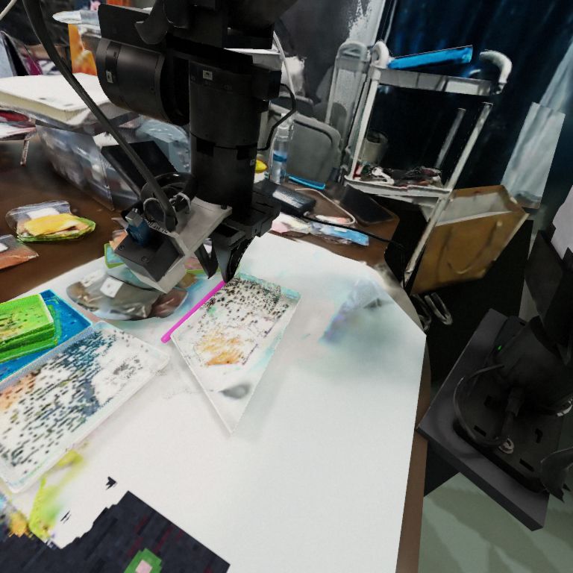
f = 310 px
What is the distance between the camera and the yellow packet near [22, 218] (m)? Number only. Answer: 0.391
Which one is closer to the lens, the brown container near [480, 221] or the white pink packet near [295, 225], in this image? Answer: white pink packet
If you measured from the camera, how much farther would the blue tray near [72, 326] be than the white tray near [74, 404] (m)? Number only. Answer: 0.054
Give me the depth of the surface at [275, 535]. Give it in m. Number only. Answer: 0.192
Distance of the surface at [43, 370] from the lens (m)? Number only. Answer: 0.251
